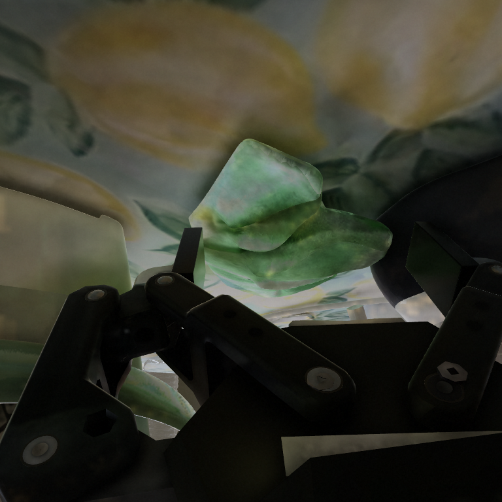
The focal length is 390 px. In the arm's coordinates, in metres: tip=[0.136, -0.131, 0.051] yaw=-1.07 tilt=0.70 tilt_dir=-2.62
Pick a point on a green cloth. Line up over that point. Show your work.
Green cloth: pixel (284, 254)
Spot straight below the gripper: (302, 220)
Offset right in the picture ≈ -0.007 m
Offset up in the picture ≈ -0.015 m
Picture right, in the arm's axes = (cos(yaw), sin(yaw)) = (cos(-1.07), sin(-1.07)) = (0.480, -0.877)
Picture up, in the arm's axes = (-sin(yaw), cos(yaw)) = (0.877, 0.480)
Move = offset right × picture right + offset up × picture up = -0.007 × (0.480, -0.877) + (-0.015) × (0.877, 0.480) = (-0.017, -0.001) m
Goal = tip + move = (0.136, -0.131) + (-0.017, -0.001) = (0.119, -0.132) m
Length of the move = √((-0.017)² + (-0.001)²) = 0.017 m
Lined up before moving (within 0.02 m)? 0.017 < 0.02, so yes
